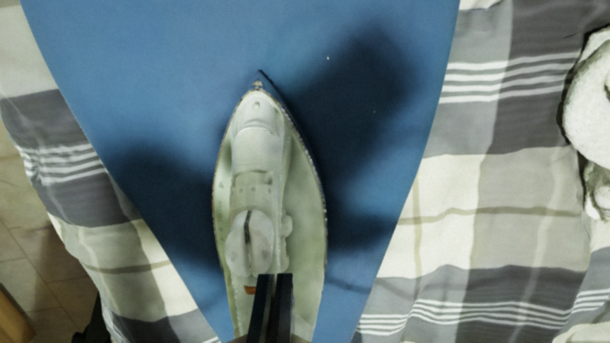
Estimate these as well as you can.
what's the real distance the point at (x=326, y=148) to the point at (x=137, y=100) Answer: about 6.9 in
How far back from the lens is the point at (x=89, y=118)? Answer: about 9.6 in
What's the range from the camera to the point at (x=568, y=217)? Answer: about 12.1 in
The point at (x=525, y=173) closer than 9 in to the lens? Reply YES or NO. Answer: NO
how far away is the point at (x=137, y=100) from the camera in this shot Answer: about 9.4 in
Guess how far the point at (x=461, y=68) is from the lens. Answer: about 10.5 in
